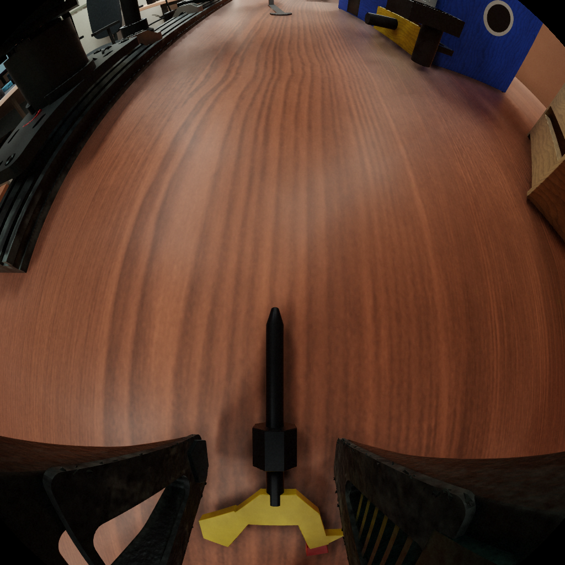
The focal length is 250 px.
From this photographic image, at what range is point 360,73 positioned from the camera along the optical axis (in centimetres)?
16.3

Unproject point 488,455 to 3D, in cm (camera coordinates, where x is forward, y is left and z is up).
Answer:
(7.0, -9.5, -8.0)

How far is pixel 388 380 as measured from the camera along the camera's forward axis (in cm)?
8.5

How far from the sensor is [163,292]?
9.6cm

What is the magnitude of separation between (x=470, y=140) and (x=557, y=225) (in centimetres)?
9.6

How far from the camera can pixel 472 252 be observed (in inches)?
4.06

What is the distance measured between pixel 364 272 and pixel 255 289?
0.044 m

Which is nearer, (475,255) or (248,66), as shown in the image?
(475,255)

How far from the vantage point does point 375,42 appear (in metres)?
0.208

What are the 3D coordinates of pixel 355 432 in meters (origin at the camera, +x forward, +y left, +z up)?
(0.078, -0.027, -0.055)

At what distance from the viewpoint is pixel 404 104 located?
0.482ft

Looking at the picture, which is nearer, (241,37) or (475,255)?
(475,255)

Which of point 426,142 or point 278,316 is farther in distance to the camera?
point 426,142

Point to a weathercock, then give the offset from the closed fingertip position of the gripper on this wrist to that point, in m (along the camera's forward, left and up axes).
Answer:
[300,511], offset (-0.006, -0.010, -0.020)

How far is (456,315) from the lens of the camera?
93 mm

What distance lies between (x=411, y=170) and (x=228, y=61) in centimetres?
19.7

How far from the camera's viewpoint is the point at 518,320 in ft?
0.298

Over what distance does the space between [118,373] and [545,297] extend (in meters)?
0.231
